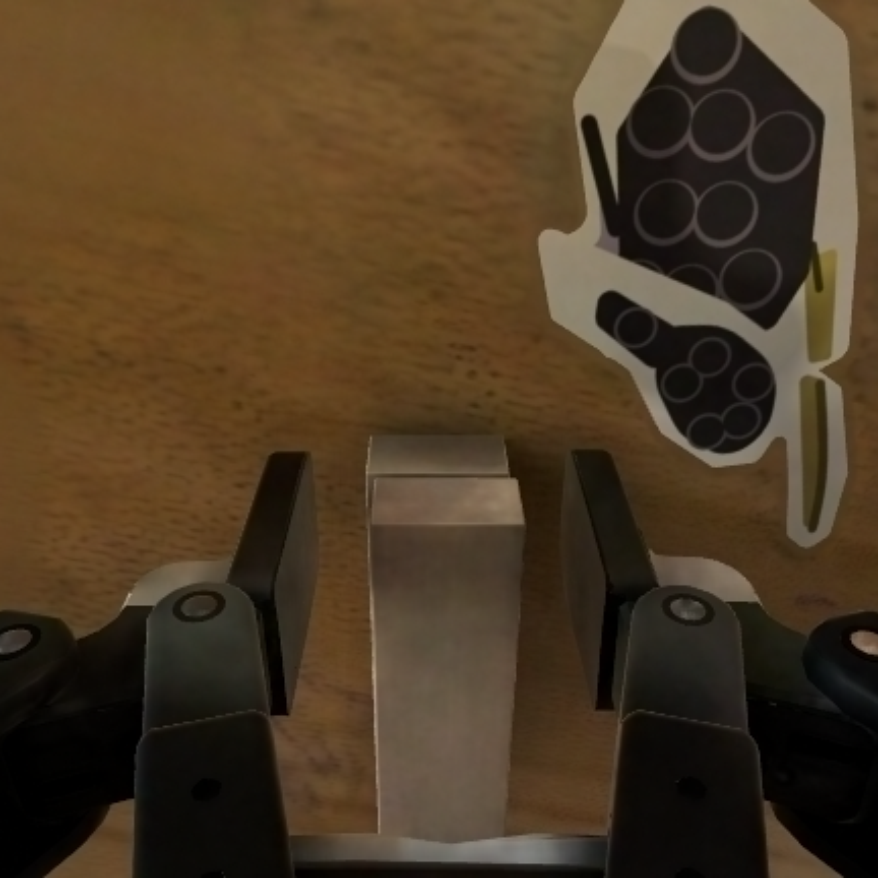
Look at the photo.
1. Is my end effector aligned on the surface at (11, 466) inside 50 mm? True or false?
False
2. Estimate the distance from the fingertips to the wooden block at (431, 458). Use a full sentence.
Measured from the fingertips, the wooden block at (431, 458) is 10 mm away.
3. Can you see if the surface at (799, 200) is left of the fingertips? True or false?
False
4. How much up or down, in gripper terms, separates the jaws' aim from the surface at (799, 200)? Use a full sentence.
The end-effector-frame vertical offset from the gripper line to the surface at (799, 200) comes out to 45 mm up.
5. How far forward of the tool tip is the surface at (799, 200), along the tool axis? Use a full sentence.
Depth-wise, along the approach, the surface at (799, 200) lies in front of the fingers by 19 mm.
